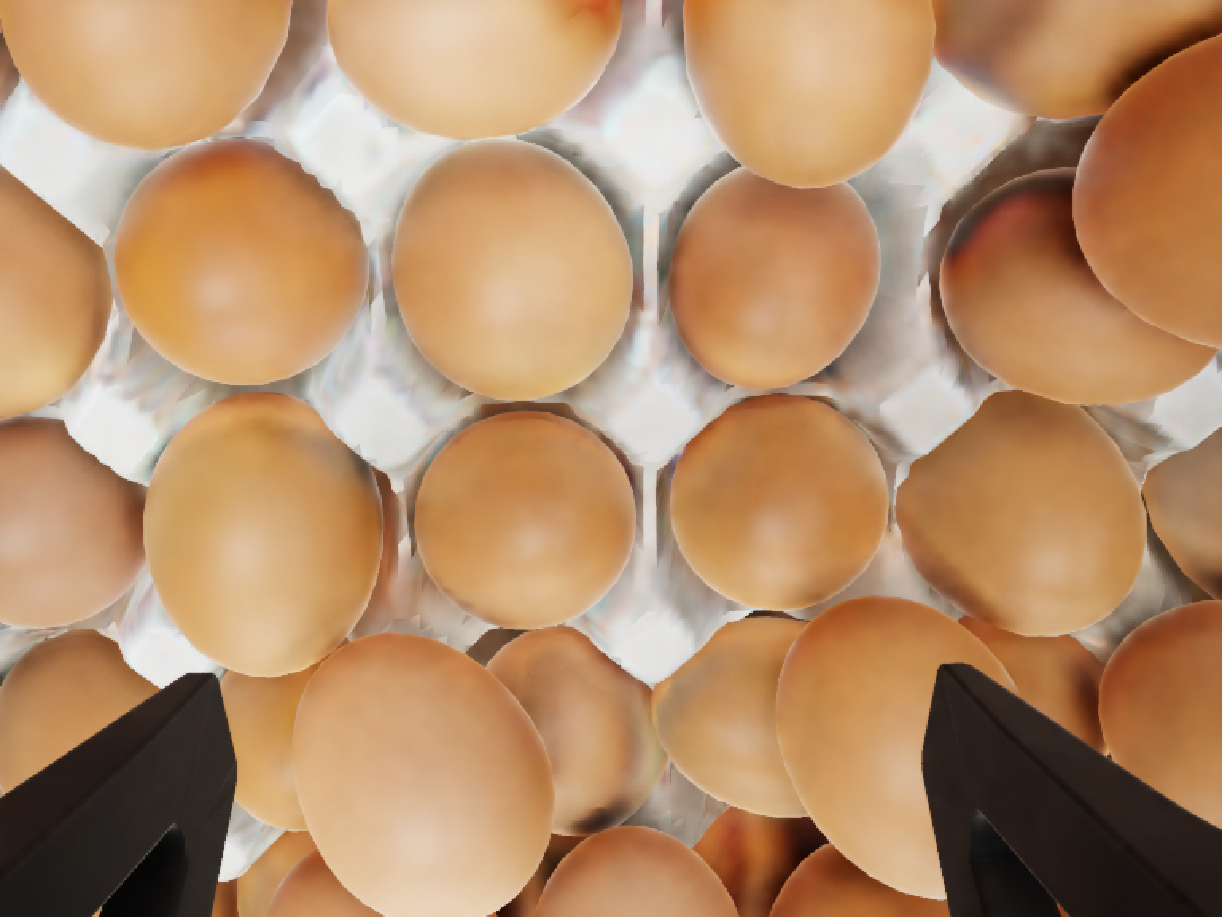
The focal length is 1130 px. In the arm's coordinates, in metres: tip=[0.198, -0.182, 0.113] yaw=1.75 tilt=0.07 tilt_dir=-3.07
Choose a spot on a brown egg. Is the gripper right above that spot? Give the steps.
Brown egg: at (529, 250)
Where the gripper would land: (578, 370)
Gap right in the image ≈ -0.008 m
Gap up in the image ≈ 0.023 m
Image right, in the arm's axes = (cos(yaw), sin(yaw)) = (cos(1.75), sin(1.75)) = (-0.178, 0.984)
Image up, in the arm's axes = (-sin(yaw), cos(yaw)) = (-0.984, -0.178)
Move = gap right × image right + gap up × image up = -0.008 × (-0.178, 0.984) + 0.023 × (-0.984, -0.178) = (-0.021, -0.012) m
Target = tip + move = (0.198, -0.182) + (-0.021, -0.012) = (0.177, -0.194) m
Distance to move = √((-0.021)² + (-0.012)²) = 0.024 m
Lined up (within 0.02 m)? 0.024 ≥ 0.02, so no
